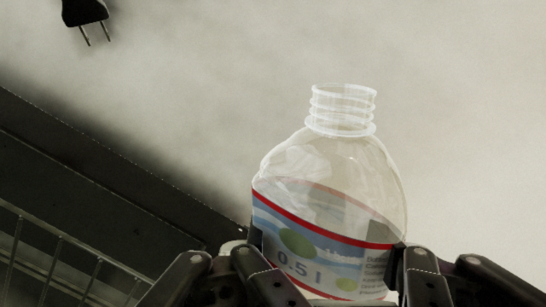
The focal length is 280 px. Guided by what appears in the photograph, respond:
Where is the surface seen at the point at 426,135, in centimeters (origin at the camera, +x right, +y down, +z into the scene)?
(10.6, -1.3, 19.1)

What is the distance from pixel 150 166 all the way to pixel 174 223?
0.07m

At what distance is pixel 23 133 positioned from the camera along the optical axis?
17.3 cm

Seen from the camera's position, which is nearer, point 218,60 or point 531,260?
point 218,60

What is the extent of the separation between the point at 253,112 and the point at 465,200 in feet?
0.56

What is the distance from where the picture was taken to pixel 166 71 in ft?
0.64

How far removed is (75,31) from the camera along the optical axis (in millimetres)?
191

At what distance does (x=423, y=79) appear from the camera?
17.6 centimetres

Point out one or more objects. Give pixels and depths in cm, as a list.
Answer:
- power cord [94, 8]: 16.5 cm

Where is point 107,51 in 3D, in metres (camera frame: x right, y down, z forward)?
(-0.115, -0.071, 0.195)

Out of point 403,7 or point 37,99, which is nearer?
point 403,7

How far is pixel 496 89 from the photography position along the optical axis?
17.3 cm

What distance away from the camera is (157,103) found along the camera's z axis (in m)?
0.21

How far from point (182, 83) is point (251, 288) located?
0.15 m

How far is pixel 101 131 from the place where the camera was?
0.22 m

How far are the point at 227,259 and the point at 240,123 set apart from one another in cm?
11.1

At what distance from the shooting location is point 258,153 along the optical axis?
0.700 ft

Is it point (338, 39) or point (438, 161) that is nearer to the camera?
point (338, 39)
